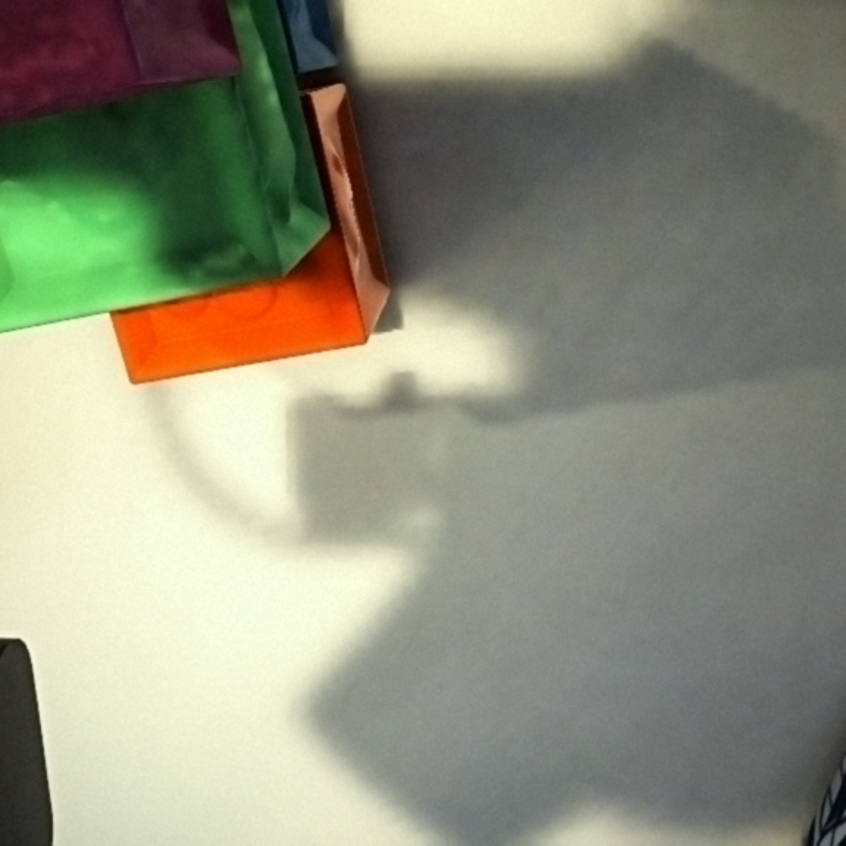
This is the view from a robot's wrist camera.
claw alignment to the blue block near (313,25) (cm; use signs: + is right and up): (-4.2, +5.7)
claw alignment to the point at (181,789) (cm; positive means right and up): (-9.3, -16.3)
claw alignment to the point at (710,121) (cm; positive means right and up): (+5.5, +3.5)
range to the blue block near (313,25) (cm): 27.6
